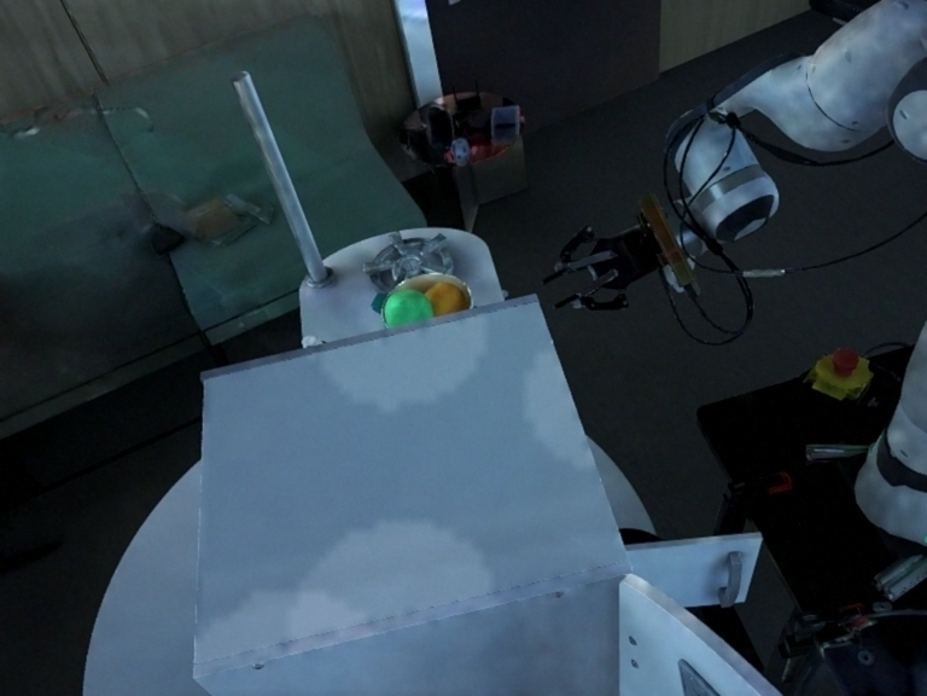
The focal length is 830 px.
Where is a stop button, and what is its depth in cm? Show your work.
Position in the image: (835, 373)
Edge pixels: (815, 366), (868, 389)
Apparent size = √((868 − 815)² + (389 − 366)²) = 58 px
Real size ≈ 9.0 cm
Depth = focal length × real size ÷ apparent size = 830 × 9.0 ÷ 58 = 128.8 cm
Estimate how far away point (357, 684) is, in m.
0.566
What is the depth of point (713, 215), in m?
1.122
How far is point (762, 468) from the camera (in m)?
1.306
